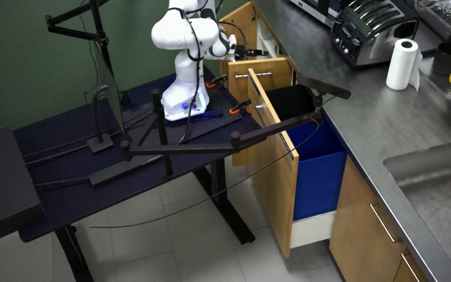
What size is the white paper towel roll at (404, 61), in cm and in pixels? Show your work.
True size ≈ 20.7 cm
Edge pixels: (401, 89), (408, 39)
Size in pixels = sqrt((408 - 401)^2 + (89 - 39)^2) = 50 px
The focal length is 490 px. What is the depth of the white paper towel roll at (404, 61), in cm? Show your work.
Distance = focal length * true size / size in pixels = 490 * 20.7 / 50 = 202.9 cm
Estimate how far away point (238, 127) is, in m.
2.08
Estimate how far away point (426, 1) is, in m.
1.93
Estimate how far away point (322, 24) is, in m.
2.44
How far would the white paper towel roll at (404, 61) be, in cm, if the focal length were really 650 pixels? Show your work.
Distance = focal length * true size / size in pixels = 650 * 20.7 / 50 = 269.1 cm
